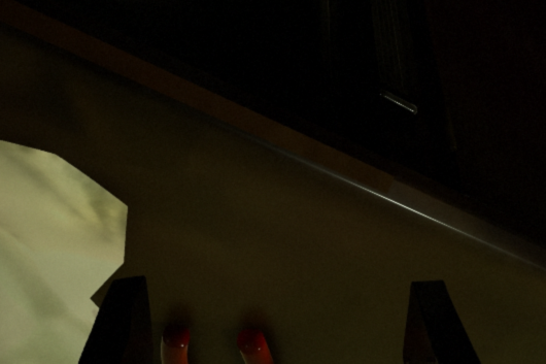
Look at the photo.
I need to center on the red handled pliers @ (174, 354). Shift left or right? left
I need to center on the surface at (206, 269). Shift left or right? left
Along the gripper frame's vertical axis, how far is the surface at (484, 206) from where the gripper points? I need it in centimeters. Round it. down by 2
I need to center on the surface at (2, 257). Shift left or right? left
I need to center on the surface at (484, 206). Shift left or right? right
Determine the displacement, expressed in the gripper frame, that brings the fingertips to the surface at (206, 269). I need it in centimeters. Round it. left by 2, then down by 4, then forward by 8
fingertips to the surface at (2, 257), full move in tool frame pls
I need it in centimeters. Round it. left by 9, then down by 4, then forward by 8
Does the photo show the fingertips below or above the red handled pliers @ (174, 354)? above
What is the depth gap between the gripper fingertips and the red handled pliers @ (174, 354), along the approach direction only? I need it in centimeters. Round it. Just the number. 9
